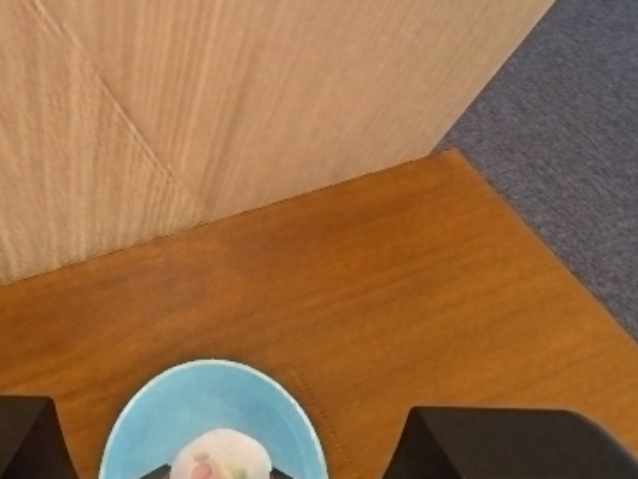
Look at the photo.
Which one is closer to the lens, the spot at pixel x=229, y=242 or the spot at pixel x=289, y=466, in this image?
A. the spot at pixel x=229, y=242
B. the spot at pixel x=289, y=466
B.
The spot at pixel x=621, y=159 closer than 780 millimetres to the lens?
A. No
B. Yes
A.
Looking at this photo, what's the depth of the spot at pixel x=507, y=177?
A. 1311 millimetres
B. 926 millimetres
A.
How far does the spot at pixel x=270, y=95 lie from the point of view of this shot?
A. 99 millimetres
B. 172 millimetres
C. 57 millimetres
B.
